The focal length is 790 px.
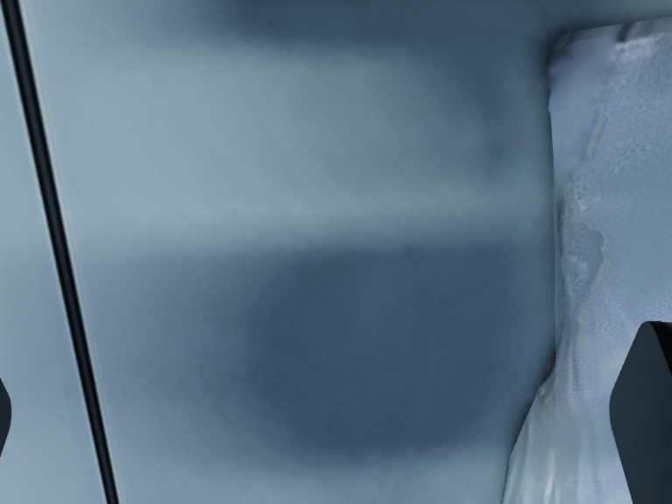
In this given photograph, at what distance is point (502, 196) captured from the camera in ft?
0.934

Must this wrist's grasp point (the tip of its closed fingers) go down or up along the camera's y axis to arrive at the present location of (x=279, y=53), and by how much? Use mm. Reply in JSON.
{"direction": "up", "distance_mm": 70}

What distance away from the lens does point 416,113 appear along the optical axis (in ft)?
0.876

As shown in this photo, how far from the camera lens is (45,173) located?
0.282 metres

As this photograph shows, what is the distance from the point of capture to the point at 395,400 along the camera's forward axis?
34.3 centimetres

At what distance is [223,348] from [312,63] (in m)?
0.129

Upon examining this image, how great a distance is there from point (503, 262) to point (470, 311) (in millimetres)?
26

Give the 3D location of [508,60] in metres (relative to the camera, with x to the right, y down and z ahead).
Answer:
(0.056, -0.062, 0.256)

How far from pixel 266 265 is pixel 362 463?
0.118 m

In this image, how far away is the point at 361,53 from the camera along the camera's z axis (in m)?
0.256

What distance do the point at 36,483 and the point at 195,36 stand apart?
9.40 inches

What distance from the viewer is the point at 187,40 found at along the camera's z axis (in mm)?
254

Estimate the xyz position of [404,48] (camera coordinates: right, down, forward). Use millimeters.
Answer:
(22, -66, 254)

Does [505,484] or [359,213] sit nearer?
[359,213]

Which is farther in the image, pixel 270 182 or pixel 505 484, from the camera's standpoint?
pixel 505 484

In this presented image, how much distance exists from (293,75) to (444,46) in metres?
0.050

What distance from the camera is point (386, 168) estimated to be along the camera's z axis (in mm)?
279

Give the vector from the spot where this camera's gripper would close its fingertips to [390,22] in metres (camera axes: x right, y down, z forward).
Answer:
(0.021, -0.078, 0.131)

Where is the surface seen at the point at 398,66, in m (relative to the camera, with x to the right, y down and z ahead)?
(0.020, -0.061, 0.258)

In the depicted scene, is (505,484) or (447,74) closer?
(447,74)

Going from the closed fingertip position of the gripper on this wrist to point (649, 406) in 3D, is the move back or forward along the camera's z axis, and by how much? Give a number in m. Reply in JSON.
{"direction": "back", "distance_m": 0.019}

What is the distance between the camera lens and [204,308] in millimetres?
315

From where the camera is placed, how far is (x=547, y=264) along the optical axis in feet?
0.989

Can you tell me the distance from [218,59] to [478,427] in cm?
19.8

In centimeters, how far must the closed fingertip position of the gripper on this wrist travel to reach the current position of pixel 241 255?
18.5

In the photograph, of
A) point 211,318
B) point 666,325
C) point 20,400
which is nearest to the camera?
point 666,325

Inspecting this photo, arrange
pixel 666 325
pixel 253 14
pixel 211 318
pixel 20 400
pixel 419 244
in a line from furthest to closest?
pixel 20 400, pixel 211 318, pixel 419 244, pixel 253 14, pixel 666 325
